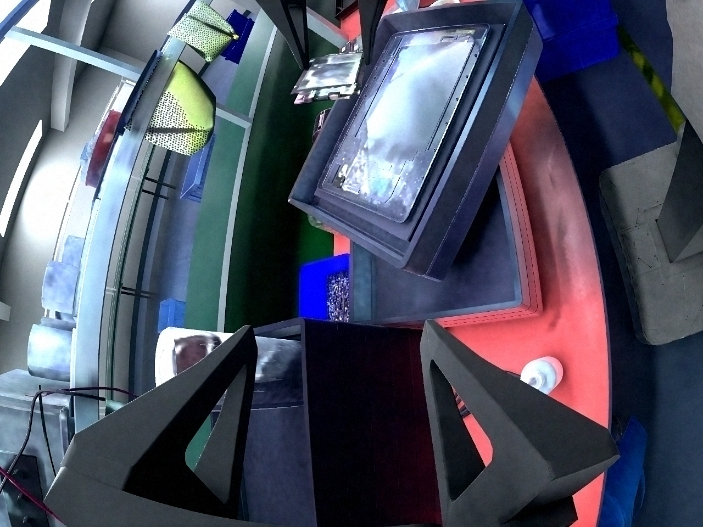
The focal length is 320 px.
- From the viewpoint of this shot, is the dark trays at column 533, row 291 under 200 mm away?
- no
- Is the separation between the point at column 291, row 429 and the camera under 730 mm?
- yes
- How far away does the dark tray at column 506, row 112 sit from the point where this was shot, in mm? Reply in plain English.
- About 267 mm from the camera.
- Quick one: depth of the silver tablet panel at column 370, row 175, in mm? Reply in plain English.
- The silver tablet panel at column 370, row 175 sits about 340 mm away.
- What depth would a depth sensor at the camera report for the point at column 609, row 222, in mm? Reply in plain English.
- I'd estimate 705 mm.
